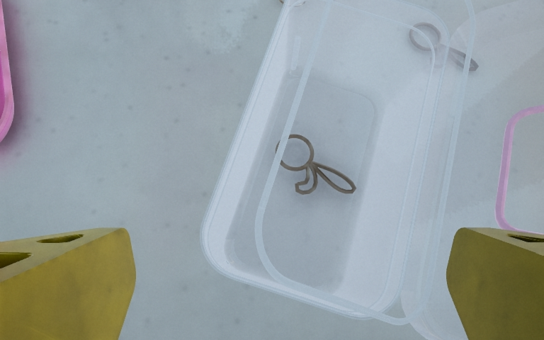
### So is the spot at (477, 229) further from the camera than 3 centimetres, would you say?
yes

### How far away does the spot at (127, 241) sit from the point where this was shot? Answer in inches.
Maybe 3.0 inches.

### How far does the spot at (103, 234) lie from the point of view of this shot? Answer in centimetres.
It's roughly 6.7 centimetres from the lens.

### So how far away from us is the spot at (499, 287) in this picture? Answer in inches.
About 2.5 inches from the camera.

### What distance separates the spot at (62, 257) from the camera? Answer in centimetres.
The depth is 5.4 centimetres.

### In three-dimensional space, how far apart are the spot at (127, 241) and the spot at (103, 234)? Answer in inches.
~0.4 inches

